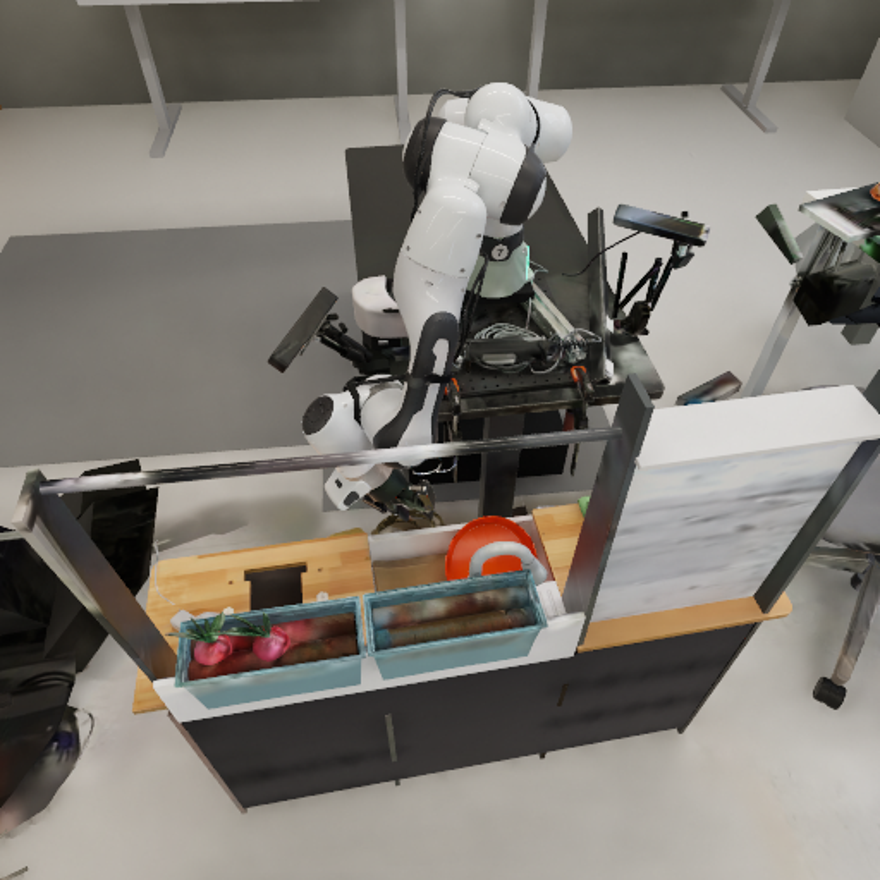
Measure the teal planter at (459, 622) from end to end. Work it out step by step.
Real size ≈ 26.5 cm
Endpoints: (366, 638), (543, 609)
Size in the image = √((543 − 366)² + (638 − 609)²) = 179 px
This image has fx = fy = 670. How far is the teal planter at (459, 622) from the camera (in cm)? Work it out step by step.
Distance from the camera = focal length × real size ÷ size in the image = 670 × 26.5 ÷ 179 = 99.2 cm
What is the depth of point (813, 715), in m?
1.64
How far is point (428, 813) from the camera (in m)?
1.49
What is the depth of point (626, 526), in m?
0.95
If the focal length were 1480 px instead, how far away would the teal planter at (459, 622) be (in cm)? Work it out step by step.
Distance from the camera = focal length × real size ÷ size in the image = 1480 × 26.5 ÷ 179 = 219.1 cm
